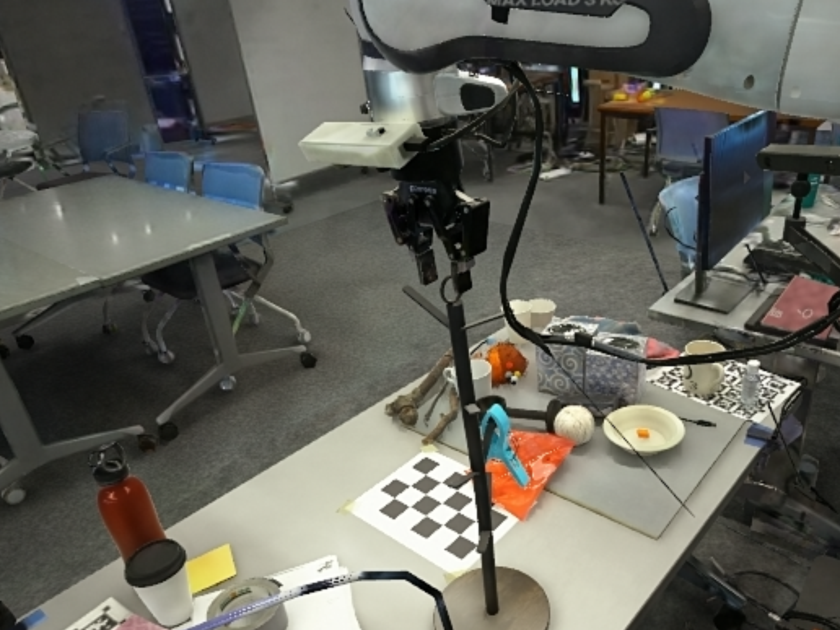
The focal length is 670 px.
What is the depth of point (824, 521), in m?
1.951
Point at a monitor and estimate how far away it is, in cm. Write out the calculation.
Location: (723, 183)
Opposite edges: (711, 312), (749, 115)
Span in pixels = √((749 − 711)² + (312 − 115)²) = 201 px
True span ≈ 51.9 cm
Distance = focal length × true span ÷ span in pixels = 670 × 51.9 ÷ 201 = 173.0 cm
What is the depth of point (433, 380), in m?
1.527
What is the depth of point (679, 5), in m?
0.421
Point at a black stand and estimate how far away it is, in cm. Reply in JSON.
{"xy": [500, 604], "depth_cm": 98.8}
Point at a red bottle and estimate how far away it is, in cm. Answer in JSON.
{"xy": [127, 520], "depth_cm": 97.9}
